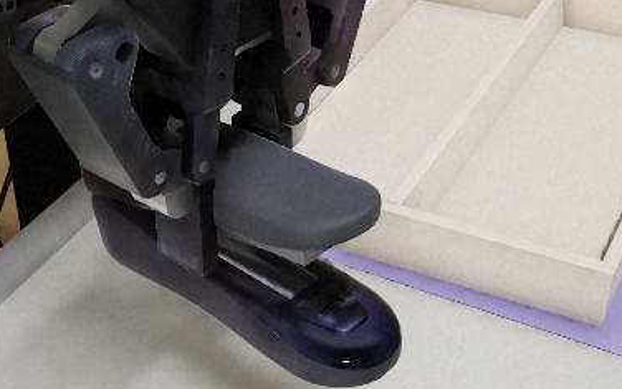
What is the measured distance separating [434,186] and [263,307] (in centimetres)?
16.6

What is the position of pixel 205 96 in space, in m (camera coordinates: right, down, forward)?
(-0.030, -0.028, 0.319)

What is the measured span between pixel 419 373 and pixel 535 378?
0.142ft

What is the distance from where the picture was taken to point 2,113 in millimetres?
578

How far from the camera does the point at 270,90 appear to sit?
0.359 meters

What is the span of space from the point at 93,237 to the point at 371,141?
14.8 cm

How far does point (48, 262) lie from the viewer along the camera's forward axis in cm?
48.6

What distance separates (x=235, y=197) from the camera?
34.4cm

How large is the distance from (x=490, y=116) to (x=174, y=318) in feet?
0.665

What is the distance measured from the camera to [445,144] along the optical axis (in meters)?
0.513

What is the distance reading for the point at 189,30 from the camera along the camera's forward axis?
31.1 cm

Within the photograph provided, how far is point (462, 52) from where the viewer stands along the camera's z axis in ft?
2.098

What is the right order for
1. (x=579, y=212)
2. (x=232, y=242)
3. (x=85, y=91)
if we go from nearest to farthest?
(x=85, y=91) → (x=232, y=242) → (x=579, y=212)

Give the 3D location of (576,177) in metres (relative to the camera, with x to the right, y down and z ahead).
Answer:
(0.123, -0.008, 0.535)

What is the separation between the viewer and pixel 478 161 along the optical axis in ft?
1.791

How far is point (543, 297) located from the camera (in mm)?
456

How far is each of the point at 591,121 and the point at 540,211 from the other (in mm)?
87

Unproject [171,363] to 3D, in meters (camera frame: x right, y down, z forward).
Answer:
(-0.054, 0.066, 0.435)

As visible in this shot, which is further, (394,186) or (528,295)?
(394,186)

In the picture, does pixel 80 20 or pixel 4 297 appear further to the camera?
pixel 4 297

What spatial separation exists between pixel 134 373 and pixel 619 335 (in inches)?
7.47

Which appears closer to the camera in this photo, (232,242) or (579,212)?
(232,242)

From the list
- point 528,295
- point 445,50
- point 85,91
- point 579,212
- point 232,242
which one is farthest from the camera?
point 445,50
